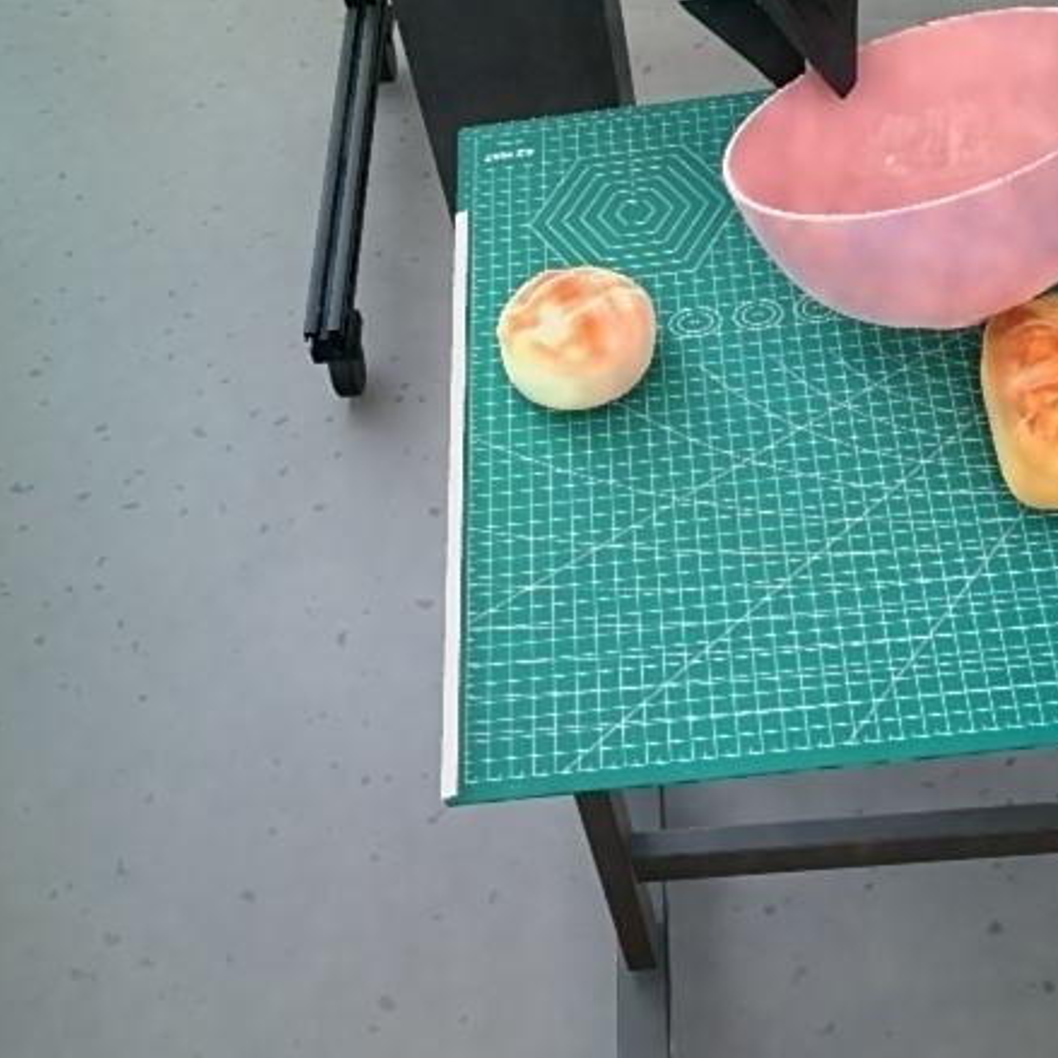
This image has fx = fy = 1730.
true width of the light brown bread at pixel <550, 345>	78 millimetres
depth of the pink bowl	897 millimetres
